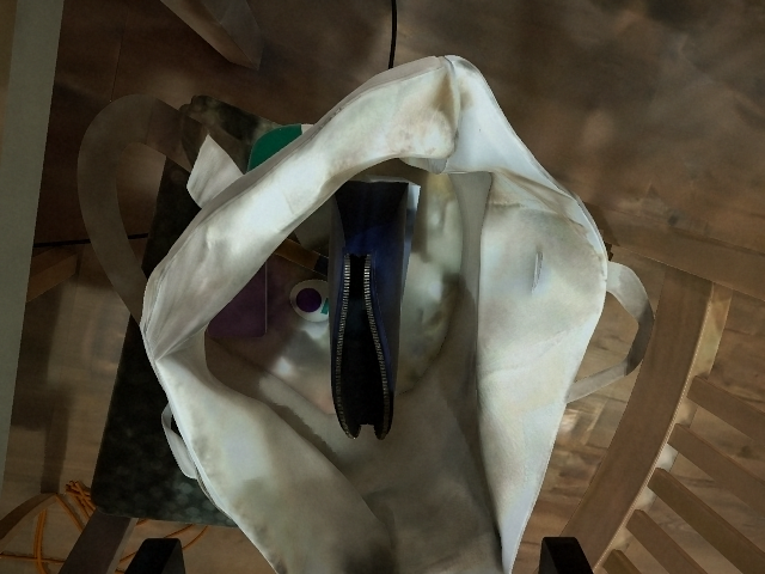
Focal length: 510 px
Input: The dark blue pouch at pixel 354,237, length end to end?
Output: 19 cm
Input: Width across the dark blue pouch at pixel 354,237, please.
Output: 5 cm
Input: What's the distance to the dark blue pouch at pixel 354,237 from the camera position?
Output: 31 cm
